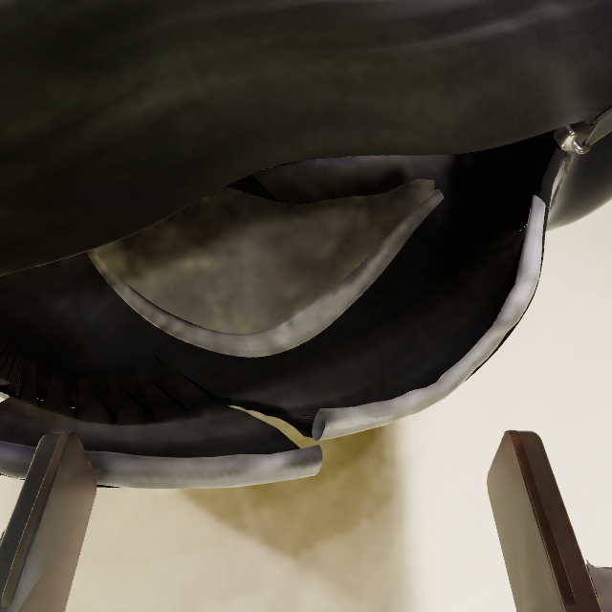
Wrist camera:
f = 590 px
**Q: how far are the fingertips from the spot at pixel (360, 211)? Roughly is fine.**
~6 in.

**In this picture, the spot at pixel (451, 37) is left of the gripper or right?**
Right.

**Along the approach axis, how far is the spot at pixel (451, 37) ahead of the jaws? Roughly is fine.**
~3 in.

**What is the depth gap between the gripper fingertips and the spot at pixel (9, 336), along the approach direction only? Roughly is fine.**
~4 in.

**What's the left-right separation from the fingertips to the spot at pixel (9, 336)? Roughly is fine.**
5 in left.

